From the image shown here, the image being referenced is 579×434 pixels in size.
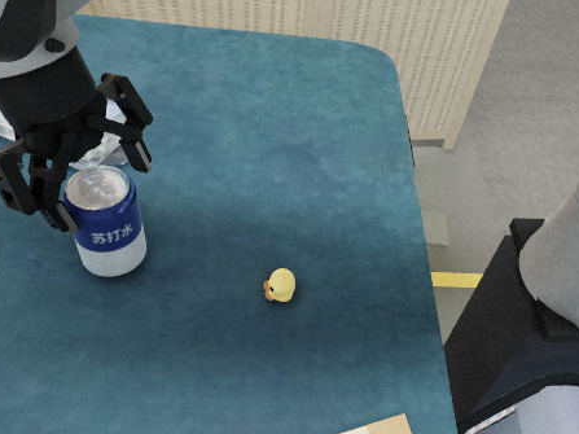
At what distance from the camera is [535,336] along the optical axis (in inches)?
27.13

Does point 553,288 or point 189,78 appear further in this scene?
point 189,78

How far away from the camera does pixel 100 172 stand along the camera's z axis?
2.089 ft

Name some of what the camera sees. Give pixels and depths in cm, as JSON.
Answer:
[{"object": "blue white drink can", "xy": [106, 209], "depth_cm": 61.3}]

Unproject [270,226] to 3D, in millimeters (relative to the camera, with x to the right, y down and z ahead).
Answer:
(-19, 10, 752)

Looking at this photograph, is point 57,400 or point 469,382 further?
point 469,382

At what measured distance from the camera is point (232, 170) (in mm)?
803

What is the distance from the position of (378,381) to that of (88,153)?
0.425 m

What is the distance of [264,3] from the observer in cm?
140.4

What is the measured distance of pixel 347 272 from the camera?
0.716 metres

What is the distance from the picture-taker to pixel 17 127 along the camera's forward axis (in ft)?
1.796

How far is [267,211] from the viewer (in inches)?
30.12

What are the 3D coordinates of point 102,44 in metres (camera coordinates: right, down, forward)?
(-0.265, -0.255, 0.936)

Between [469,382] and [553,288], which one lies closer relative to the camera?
[553,288]

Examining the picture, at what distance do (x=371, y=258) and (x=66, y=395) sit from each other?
335 mm

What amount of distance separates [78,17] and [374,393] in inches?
28.21

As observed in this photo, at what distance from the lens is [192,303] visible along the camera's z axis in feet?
2.249

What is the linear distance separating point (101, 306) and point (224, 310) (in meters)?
0.121
